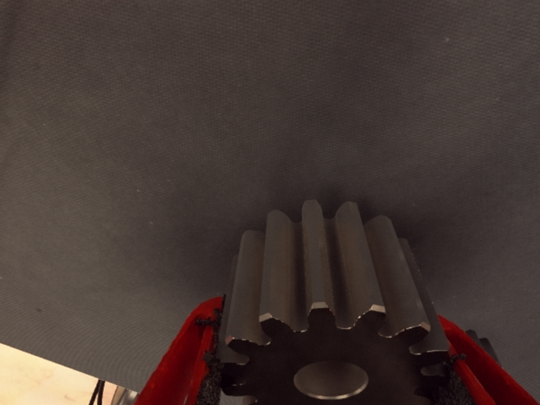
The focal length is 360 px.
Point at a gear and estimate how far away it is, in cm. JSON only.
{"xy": [299, 342], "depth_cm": 6.9}
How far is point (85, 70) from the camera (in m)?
0.087
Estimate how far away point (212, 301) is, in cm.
9.5
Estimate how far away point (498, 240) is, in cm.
11.0
